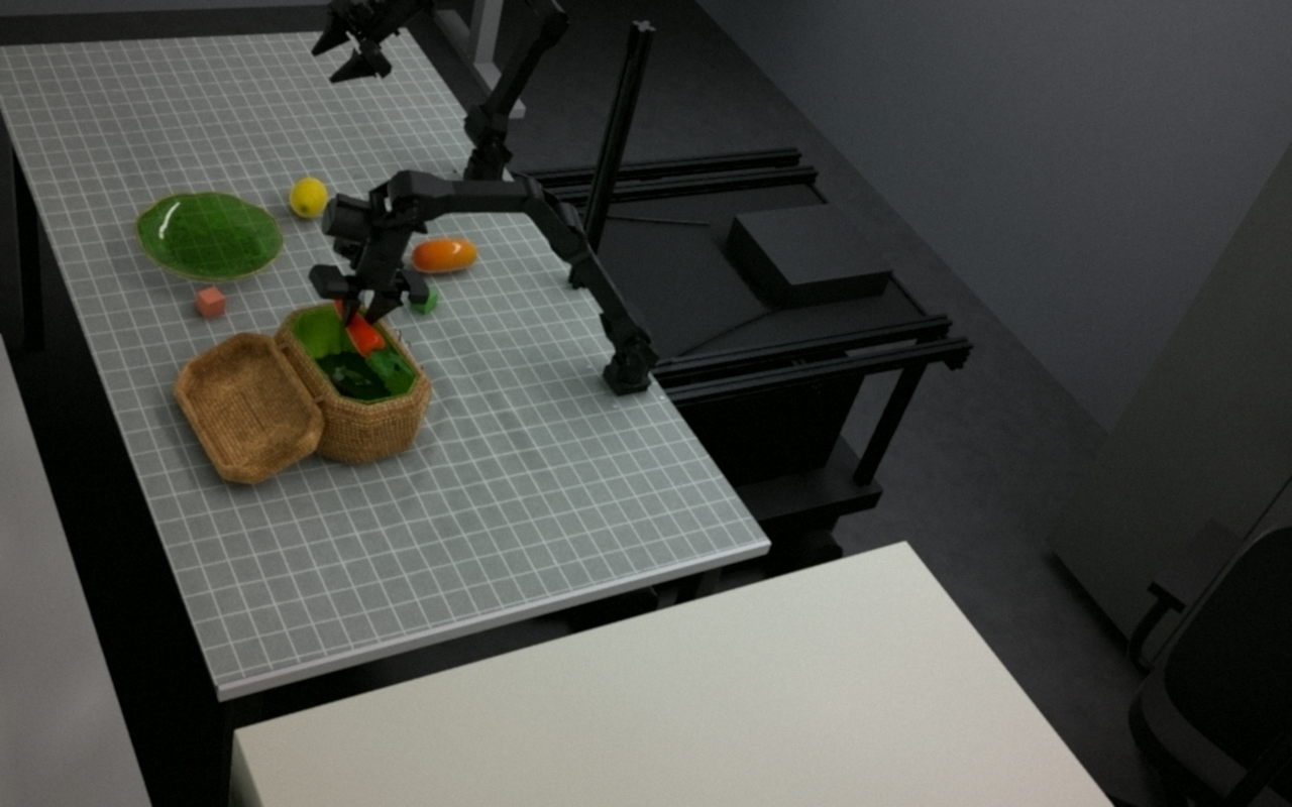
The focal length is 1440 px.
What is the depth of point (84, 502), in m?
3.02
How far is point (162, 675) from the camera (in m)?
2.76
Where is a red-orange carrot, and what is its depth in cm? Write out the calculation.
Location: (369, 342)
Edges: (350, 323), (399, 375)
Size in the image = sqrt((399 - 350)^2 + (375 - 323)^2) = 71 px
True size: about 11.7 cm
Depth = focal length * true size / size in the image = 1440 * 11.7 / 71 = 237.3 cm
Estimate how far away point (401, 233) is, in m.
2.16
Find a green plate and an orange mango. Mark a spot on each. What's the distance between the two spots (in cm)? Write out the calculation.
Green plate: pixel (205, 245), depth: about 253.4 cm
Orange mango: pixel (461, 253), depth: about 261.3 cm
Offset across the image: about 44.0 cm
Depth offset = 261.3 - 253.4 = 7.9 cm
Distance = sqrt(offset across the image^2 + depth offset^2) = sqrt(44.0^2 + 7.9^2) = 44.7 cm
